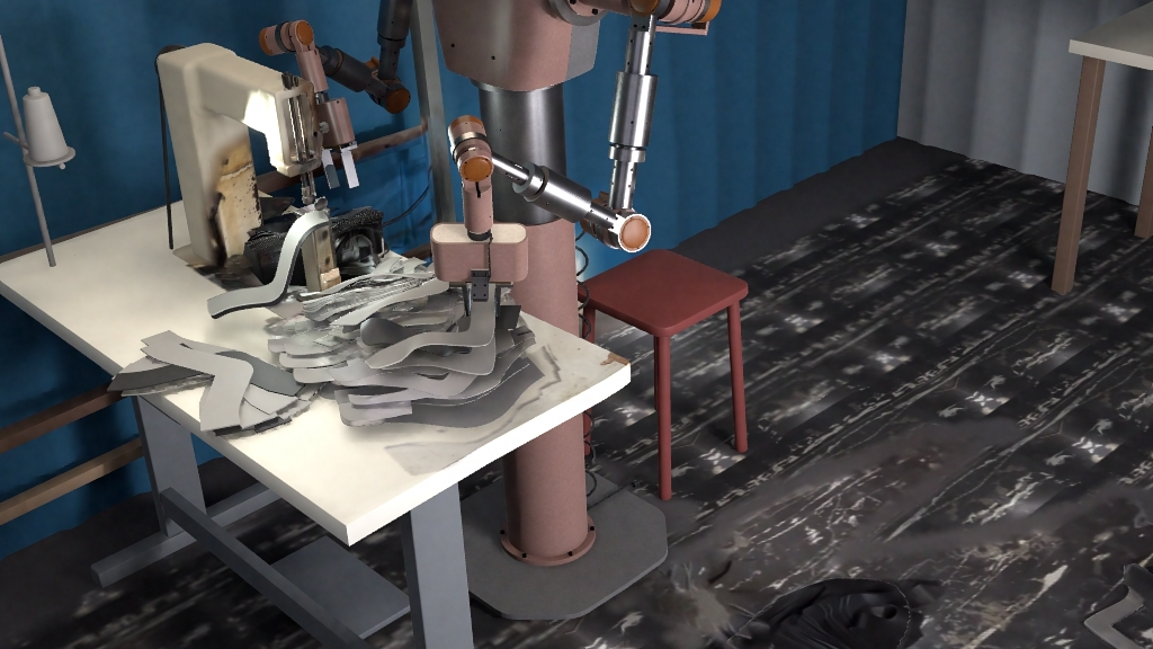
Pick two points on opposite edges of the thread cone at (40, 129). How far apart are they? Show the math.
Actual size ≈ 12.5 cm
Edge pixels: (28, 92), (51, 161)
Apparent size = √((51 − 28)² + (161 − 92)²) = 73 px
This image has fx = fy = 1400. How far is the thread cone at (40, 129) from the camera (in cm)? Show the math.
Depth = focal length × actual size ÷ apparent size = 1400 × 12.5 ÷ 73 = 239.7 cm
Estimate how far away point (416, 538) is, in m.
2.246
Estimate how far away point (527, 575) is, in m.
2.969
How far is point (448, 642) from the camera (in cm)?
238.8
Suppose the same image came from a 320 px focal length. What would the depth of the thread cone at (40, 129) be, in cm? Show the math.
Depth = focal length × actual size ÷ apparent size = 320 × 12.5 ÷ 73 = 54.8 cm
